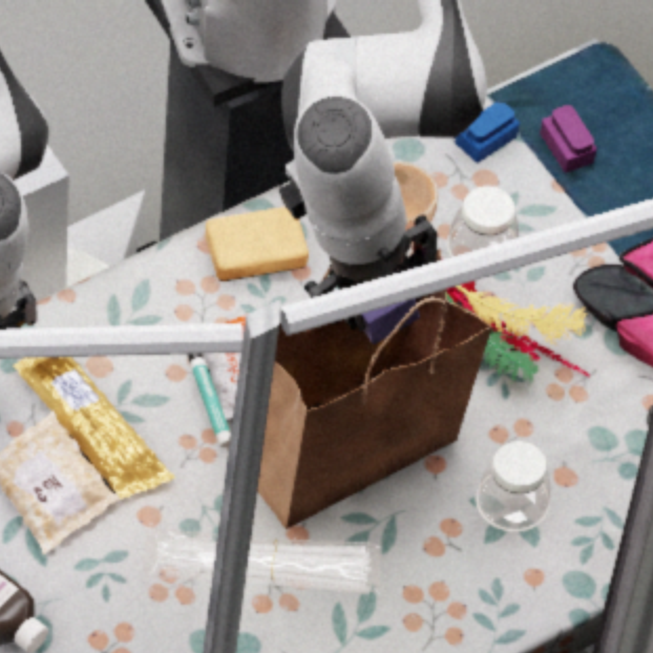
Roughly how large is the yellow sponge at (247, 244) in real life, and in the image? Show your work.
Real size ≈ 10.1 cm
Opposite edges: (210, 251), (304, 235)
Apparent size = √((304 - 210)² + (251 - 235)²) = 95 px
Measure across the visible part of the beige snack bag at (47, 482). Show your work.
Real size ≈ 8.6 cm
Opposite edges: (14, 507), (82, 458)
Apparent size = √((82 - 14)² + (507 - 458)²) = 84 px
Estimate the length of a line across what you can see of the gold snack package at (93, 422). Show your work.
Real size ≈ 5.3 cm
Opposite edges: (74, 438), (113, 406)
Apparent size = √((113 - 74)² + (438 - 406)²) = 50 px
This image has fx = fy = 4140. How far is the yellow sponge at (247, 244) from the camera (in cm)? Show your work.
Distance = focal length × real size / apparent size = 4140 × 10.1 / 95 = 440.1 cm
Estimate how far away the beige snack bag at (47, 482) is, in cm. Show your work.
Distance = focal length × real size / apparent size = 4140 × 8.6 / 84 = 423.9 cm
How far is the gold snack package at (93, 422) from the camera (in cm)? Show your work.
Distance = focal length × real size / apparent size = 4140 × 5.3 / 50 = 438.8 cm
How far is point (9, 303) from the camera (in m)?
4.009
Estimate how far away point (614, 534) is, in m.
4.189
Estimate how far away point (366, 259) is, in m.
3.863
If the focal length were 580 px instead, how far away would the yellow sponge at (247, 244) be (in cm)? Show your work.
Distance = focal length × real size / apparent size = 580 × 10.1 / 95 = 61.7 cm
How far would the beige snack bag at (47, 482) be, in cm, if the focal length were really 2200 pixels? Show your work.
Distance = focal length × real size / apparent size = 2200 × 8.6 / 84 = 225.2 cm
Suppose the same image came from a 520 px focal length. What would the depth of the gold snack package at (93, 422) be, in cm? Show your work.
Distance = focal length × real size / apparent size = 520 × 5.3 / 50 = 55.1 cm
